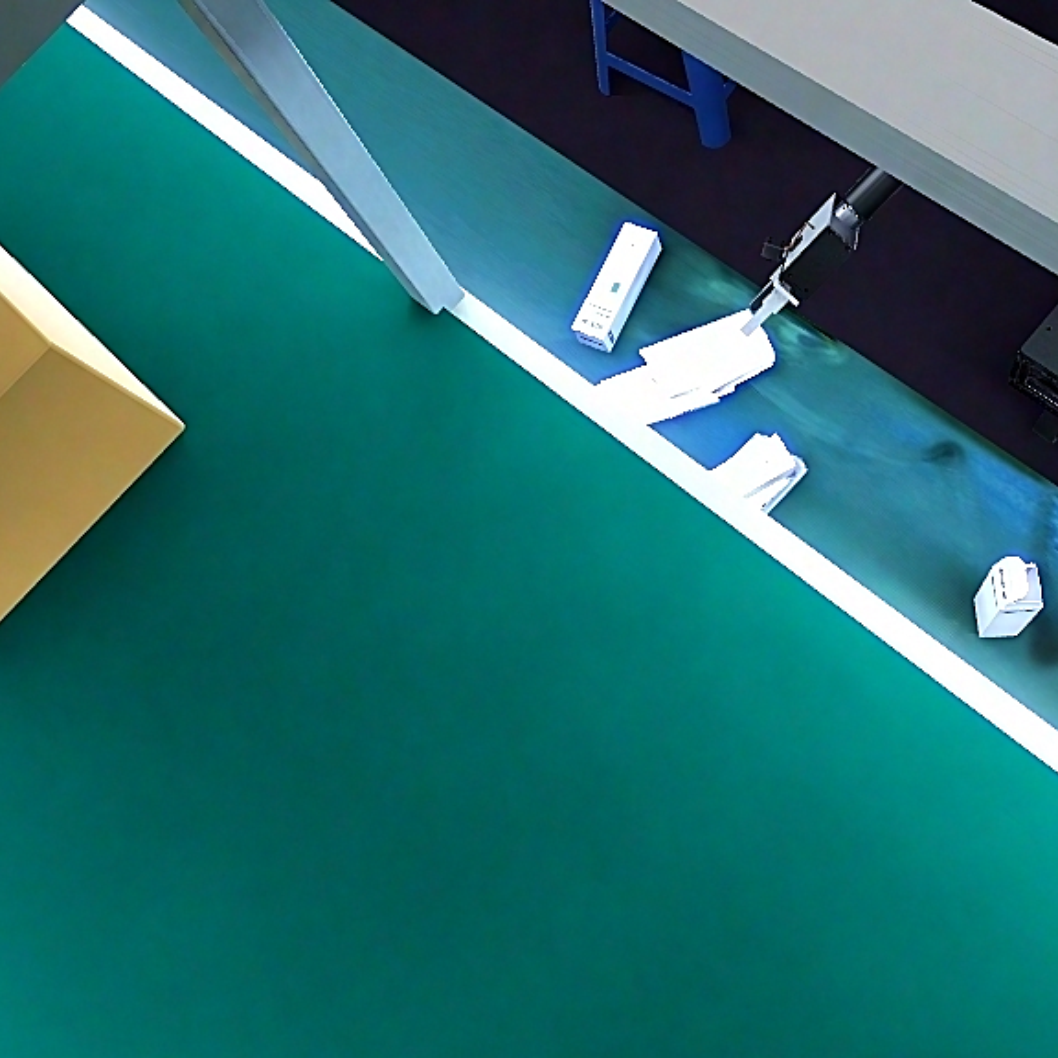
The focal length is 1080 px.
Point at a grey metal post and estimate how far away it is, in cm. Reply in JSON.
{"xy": [349, 175], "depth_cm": 86.8}
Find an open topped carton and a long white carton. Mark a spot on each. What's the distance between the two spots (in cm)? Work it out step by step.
Open topped carton: at (1016, 590), depth ~ 113.8 cm
Long white carton: at (612, 311), depth ~ 149.7 cm
Difference in the image plane ~ 57.0 cm
Depth difference = 149.7 - 113.8 = 35.9 cm
Straight-line distance = sqrt(difference in the image plane**2 + depth difference**2) = sqrt(57.0**2 + 35.9**2) = 67.4 cm
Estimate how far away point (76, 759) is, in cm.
102.0
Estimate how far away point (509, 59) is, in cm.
259.9
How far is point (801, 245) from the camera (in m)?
1.295
